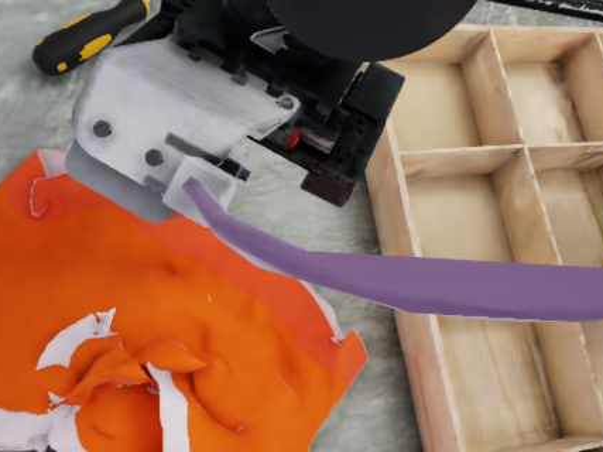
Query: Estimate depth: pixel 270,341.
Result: Its depth is about 0.394 m.
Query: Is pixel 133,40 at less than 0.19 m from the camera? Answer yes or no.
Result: no
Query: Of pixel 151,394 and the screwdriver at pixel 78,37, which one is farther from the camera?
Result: I'd go with the screwdriver at pixel 78,37.
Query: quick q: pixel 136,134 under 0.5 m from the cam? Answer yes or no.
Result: yes
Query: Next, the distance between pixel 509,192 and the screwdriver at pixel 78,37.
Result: They're about 0.355 m apart.
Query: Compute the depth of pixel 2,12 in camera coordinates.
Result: Roughly 0.443 m from the viewpoint.
